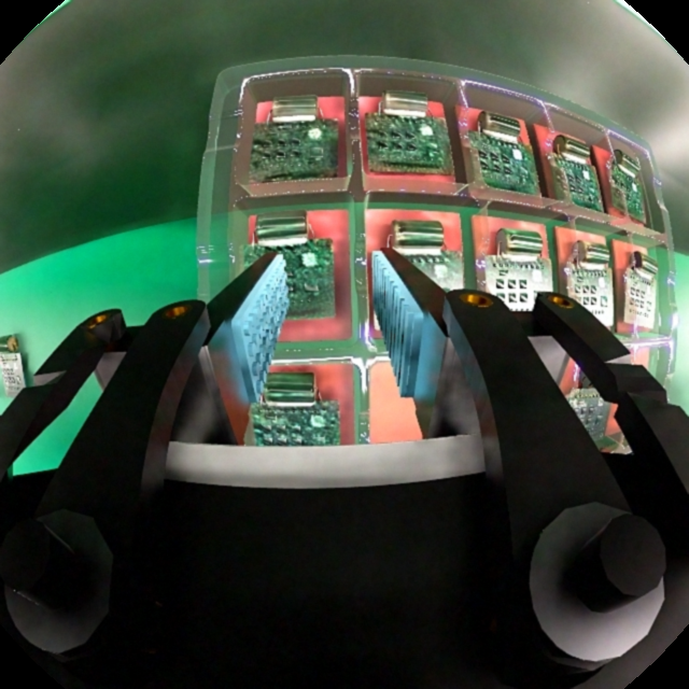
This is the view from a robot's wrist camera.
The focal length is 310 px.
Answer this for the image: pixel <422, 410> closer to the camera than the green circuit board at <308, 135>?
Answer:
Yes
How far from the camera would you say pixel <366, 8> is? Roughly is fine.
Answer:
15 cm
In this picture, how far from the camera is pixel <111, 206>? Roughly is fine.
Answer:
16 cm
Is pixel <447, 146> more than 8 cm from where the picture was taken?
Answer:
Yes
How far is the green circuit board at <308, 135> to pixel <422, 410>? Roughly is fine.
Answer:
17 cm
